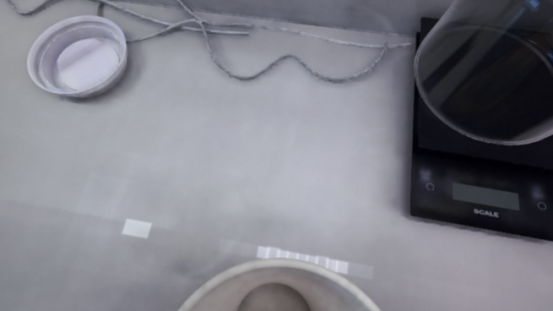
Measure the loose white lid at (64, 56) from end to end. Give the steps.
Real size ~ 9.6 cm
Edges: (28, 56), (126, 56)
Size in pixels = 126 - 28 = 98 px
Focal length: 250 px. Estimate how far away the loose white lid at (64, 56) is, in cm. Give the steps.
Depth = focal length * real size / size in pixels = 250 * 9.6 / 98 = 24.5 cm
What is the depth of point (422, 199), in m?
0.20
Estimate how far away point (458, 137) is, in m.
0.20
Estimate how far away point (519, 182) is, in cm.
20.1
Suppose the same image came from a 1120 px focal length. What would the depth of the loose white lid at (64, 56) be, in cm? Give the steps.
Depth = focal length * real size / size in pixels = 1120 * 9.6 / 98 = 109.7 cm
